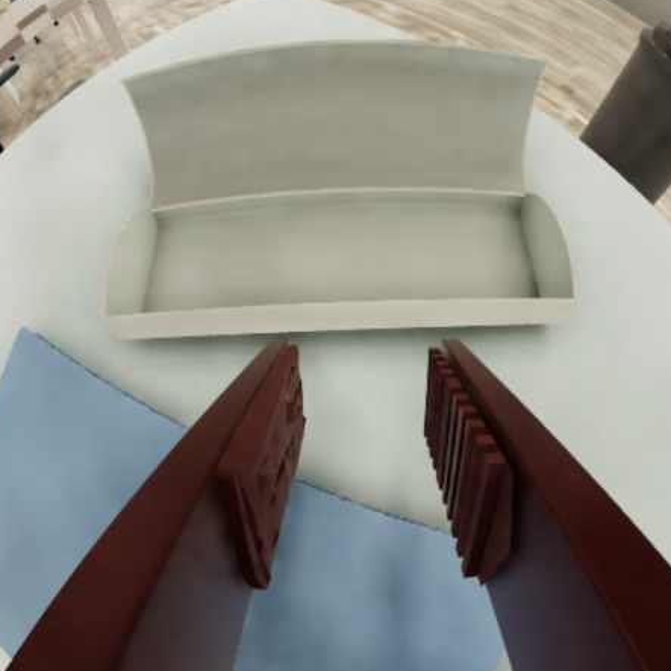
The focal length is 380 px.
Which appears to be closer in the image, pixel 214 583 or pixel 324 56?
pixel 214 583

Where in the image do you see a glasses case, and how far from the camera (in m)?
(365, 159), 0.130 m

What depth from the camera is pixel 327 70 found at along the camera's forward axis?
0.348ft

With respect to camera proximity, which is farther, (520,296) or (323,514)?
(520,296)

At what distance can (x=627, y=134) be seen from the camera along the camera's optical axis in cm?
33.7

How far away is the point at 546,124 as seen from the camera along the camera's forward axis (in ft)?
0.502

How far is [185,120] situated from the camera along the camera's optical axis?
0.120 metres

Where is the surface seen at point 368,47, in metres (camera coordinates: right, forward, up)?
(0.008, 0.097, 0.093)

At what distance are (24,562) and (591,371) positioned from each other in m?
0.227

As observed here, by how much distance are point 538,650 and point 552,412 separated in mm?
102

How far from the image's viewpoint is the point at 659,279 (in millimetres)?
121

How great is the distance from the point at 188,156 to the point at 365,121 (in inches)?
2.76

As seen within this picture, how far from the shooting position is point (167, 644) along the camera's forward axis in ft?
0.065

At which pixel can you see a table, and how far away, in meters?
(112, 38), 0.897 meters

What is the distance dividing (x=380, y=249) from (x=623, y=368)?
0.336ft

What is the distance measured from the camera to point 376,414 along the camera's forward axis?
0.114 meters

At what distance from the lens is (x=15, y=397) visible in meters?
0.113

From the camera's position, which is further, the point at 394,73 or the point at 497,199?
the point at 497,199

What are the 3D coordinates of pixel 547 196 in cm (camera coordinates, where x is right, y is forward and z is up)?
(9.1, 13.7, 6.2)
